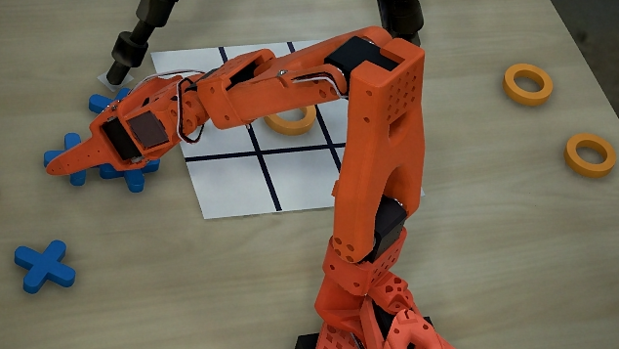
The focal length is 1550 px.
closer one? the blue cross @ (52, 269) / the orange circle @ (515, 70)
blue cross
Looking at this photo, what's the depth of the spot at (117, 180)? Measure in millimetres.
1169
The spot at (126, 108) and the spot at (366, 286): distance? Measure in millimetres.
215
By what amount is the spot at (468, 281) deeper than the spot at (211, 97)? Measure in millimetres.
157
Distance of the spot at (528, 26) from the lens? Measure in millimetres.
1377
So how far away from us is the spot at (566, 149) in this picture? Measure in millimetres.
1267
